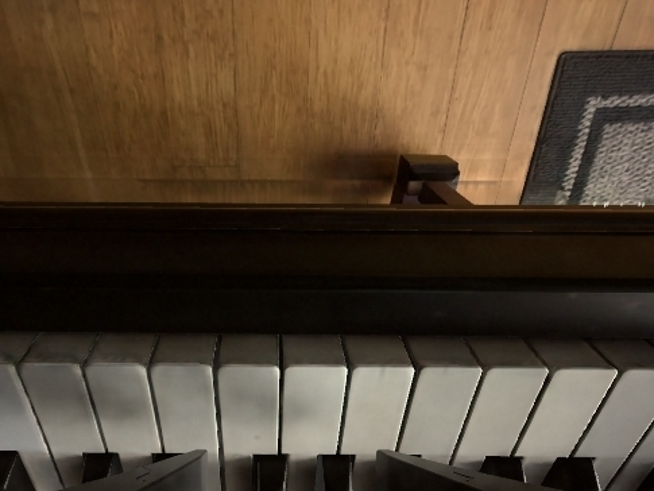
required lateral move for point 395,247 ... right
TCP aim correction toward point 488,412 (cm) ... right by 7, then up by 1
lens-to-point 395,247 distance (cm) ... 17
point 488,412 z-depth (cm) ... 16
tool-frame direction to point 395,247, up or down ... up
